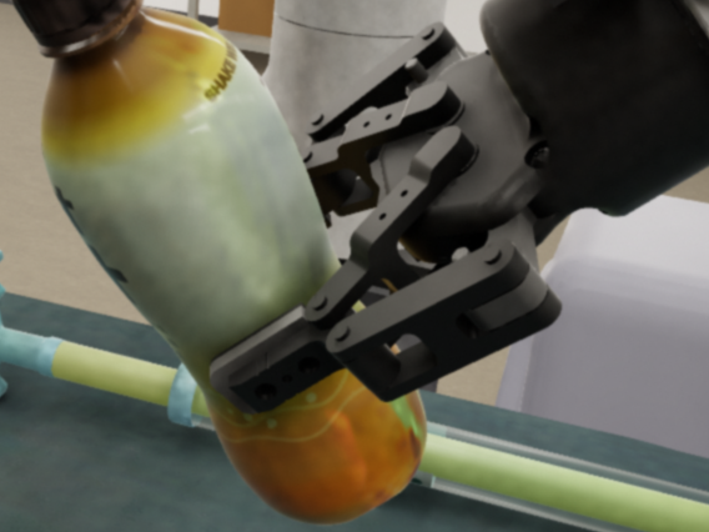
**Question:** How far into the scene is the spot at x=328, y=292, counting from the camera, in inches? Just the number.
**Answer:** 13.6

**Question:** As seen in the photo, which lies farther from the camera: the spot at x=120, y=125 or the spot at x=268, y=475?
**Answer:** spot at x=268, y=475

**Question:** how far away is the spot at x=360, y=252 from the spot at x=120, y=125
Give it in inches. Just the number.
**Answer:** 3.0

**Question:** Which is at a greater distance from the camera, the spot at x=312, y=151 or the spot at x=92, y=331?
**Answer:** spot at x=92, y=331

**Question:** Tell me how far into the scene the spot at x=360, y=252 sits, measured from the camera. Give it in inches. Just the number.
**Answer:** 13.5

